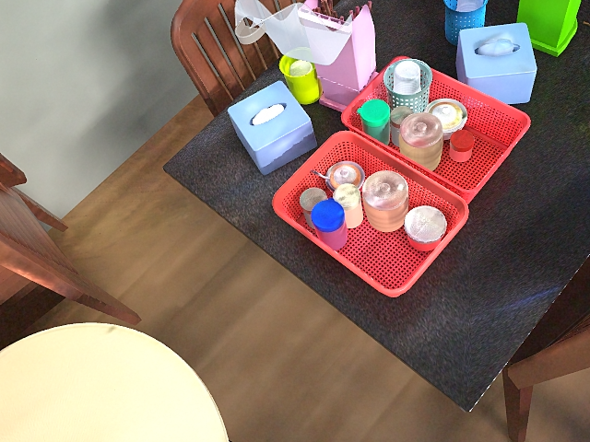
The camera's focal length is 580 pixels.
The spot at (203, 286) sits 190.9 cm from the camera.
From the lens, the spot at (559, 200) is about 107.0 cm away.
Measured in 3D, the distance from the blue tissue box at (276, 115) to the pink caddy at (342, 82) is 15.0 cm.
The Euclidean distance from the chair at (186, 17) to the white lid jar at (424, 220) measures 66.6 cm.
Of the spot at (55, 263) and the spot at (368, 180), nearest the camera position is the spot at (368, 180).
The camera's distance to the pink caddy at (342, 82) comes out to 116.9 cm.
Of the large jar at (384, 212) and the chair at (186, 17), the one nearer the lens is the large jar.
